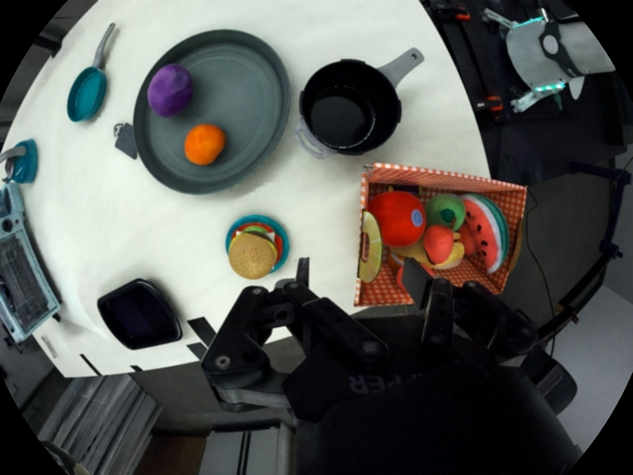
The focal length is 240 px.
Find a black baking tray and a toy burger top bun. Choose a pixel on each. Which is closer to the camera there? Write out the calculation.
Black baking tray: at (131, 316), depth: about 40.5 cm
Toy burger top bun: at (246, 250), depth: about 29.6 cm
Comparison: 29.6 < 40.5
Closer: toy burger top bun
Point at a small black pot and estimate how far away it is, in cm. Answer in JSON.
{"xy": [366, 109], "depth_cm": 30.4}
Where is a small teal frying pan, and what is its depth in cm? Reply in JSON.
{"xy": [89, 99], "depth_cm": 25.3}
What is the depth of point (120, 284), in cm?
38.3
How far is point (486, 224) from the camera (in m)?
0.286
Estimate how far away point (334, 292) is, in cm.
39.8
